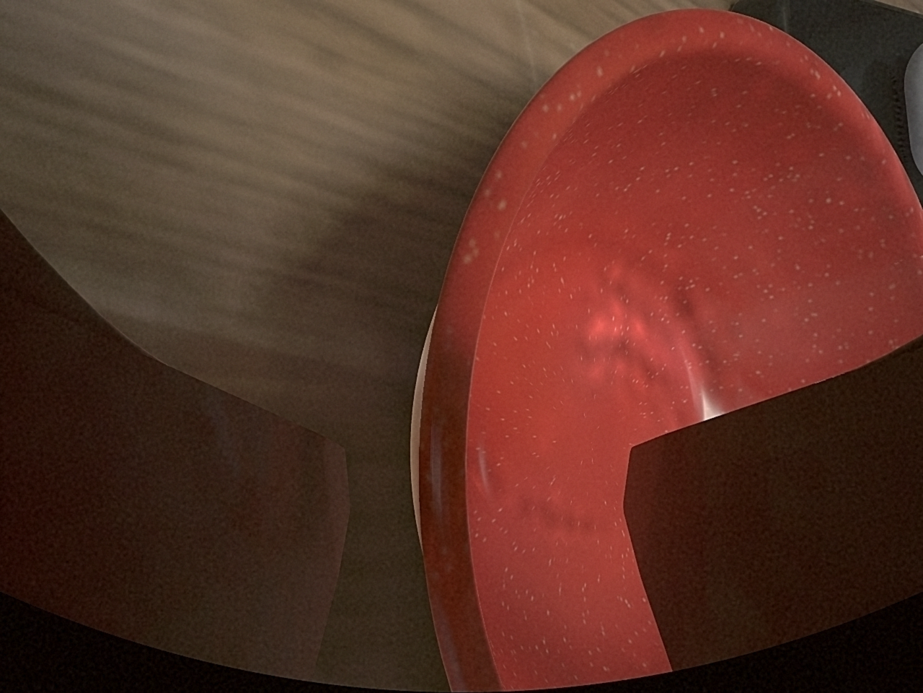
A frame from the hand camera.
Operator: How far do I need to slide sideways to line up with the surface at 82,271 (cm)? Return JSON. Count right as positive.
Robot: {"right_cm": -6.6}
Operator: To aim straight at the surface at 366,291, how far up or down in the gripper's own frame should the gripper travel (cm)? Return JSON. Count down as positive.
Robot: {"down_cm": -0.3}
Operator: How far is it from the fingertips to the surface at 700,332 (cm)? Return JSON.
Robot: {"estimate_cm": 11.5}
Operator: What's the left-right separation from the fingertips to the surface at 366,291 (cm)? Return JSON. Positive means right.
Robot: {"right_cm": -2.3}
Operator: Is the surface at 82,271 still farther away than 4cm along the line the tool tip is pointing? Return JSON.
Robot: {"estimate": false}
